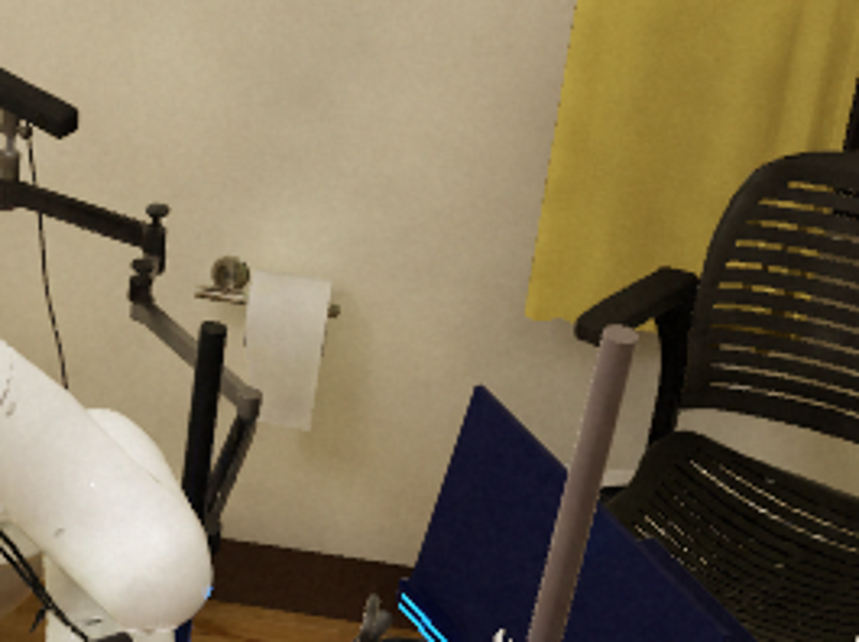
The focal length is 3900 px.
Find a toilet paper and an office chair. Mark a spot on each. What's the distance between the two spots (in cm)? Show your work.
Toilet paper: at (270, 342), depth ≈ 494.5 cm
Office chair: at (779, 569), depth ≈ 461.6 cm
Difference in the image plane ≈ 66.4 cm
Depth difference = 494.5 - 461.6 = 32.9 cm
Distance = √(difference in the image plane² + depth difference²) = √(66.4² + 32.9²) = 74.1 cm
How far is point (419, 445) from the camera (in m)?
5.13
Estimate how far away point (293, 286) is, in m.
4.93
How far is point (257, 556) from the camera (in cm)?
525.4
